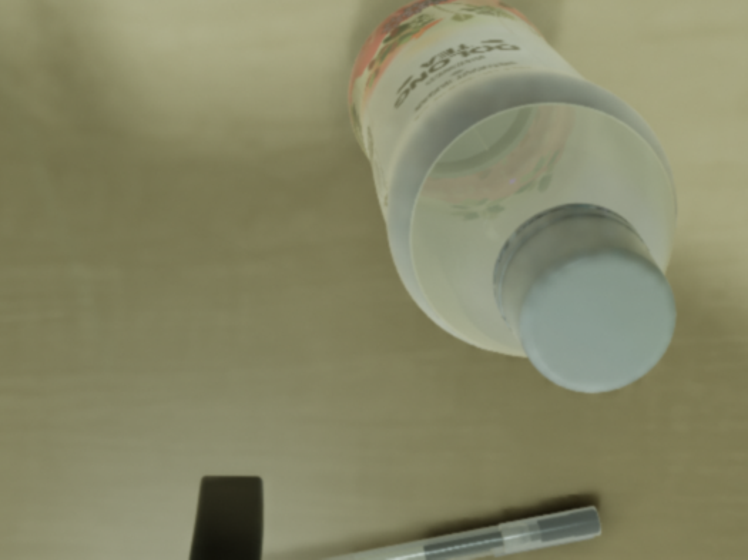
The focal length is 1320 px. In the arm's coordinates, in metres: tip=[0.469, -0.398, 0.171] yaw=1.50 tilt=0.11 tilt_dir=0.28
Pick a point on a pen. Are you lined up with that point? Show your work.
Pen: at (536, 535)
Where the gripper would land: (397, 210)
Error right in the image ≈ 0.078 m
Error up in the image ≈ -0.168 m
Image right, in the arm's axes = (cos(yaw), sin(yaw)) = (cos(1.50), sin(1.50)) = (0.071, 0.997)
Image up, in the arm's axes = (-sin(yaw), cos(yaw)) = (-0.997, 0.071)
Move = error right × image right + error up × image up = 0.078 × (0.071, 0.997) + (-0.168) × (-0.997, 0.071) = (0.173, 0.066) m
Goal = tip + move = (0.469, -0.398) + (0.173, 0.066) = (0.642, -0.332) m
Distance to move = √(0.173² + 0.066²) = 0.185 m
Lined up (within 0.02 m)? 0.185 ≥ 0.02, so no
